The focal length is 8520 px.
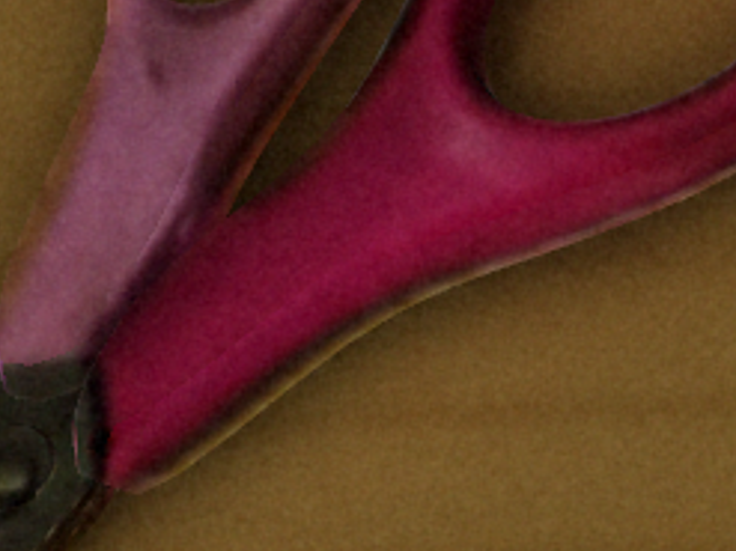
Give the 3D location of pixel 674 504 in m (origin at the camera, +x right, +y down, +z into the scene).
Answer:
(0.020, 0.015, 0.543)

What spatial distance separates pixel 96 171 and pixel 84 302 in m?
0.01

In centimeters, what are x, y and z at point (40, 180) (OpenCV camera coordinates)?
(-2.2, -0.6, 56.9)

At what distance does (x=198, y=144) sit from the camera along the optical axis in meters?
0.56

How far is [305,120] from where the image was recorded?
56.8 cm

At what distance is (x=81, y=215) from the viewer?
1.822ft

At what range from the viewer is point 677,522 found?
1.779ft

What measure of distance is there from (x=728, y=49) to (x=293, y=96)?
1.15 inches

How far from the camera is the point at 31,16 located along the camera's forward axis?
0.58 metres

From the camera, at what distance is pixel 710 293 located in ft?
1.81

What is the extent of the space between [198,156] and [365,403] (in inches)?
0.78

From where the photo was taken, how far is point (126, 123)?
559mm

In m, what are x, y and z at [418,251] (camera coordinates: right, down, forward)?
(0.003, -0.002, 0.551)

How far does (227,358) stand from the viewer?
54.8cm

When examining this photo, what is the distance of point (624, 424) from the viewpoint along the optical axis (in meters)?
0.55
